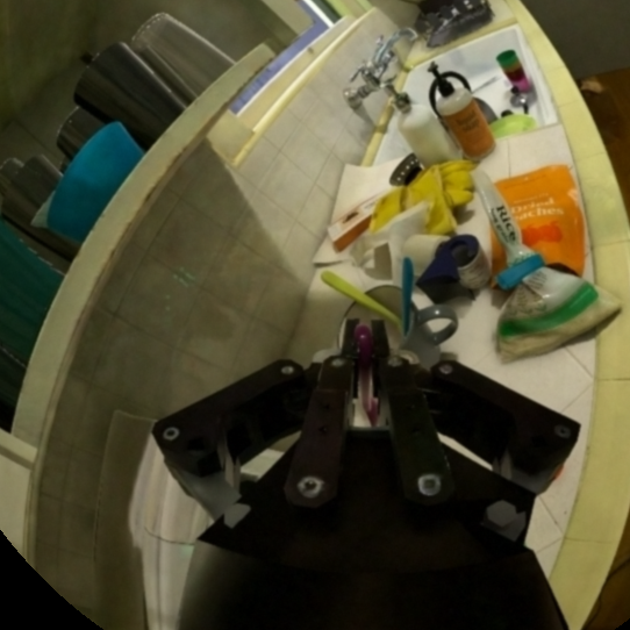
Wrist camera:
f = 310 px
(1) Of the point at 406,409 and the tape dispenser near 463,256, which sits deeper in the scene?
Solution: tape dispenser near 463,256
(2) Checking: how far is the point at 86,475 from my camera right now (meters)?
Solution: 0.351
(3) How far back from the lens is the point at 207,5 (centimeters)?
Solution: 21.2
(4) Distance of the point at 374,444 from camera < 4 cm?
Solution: No.
